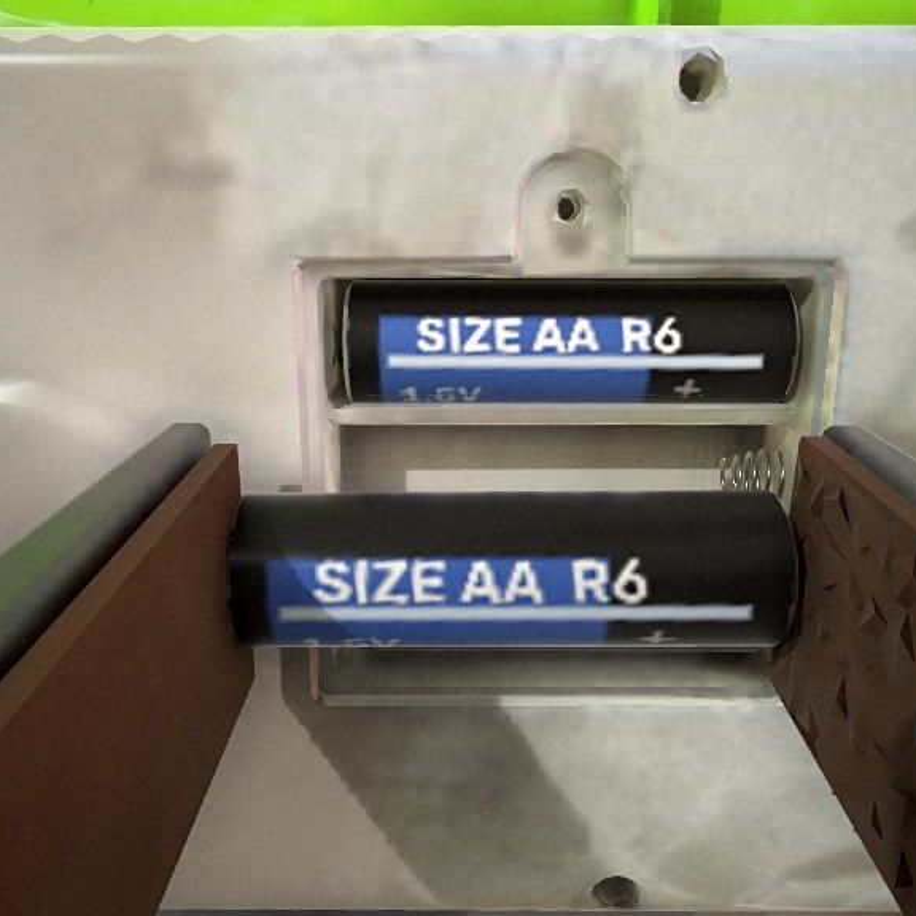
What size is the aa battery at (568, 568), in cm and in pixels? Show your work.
Real size ~ 4.8 cm
Edge pixels: (224, 568), (797, 568)
Size in the image = 797 - 224 = 573 px
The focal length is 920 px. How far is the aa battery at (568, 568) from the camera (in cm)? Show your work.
Distance from the camera = focal length * real size / size in the image = 920 * 4.8 / 573 = 7.7 cm
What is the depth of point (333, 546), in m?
0.08
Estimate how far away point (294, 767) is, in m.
0.11
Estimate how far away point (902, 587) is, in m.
0.06
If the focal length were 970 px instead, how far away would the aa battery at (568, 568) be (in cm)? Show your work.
Distance from the camera = focal length * real size / size in the image = 970 * 4.8 / 573 = 8.1 cm
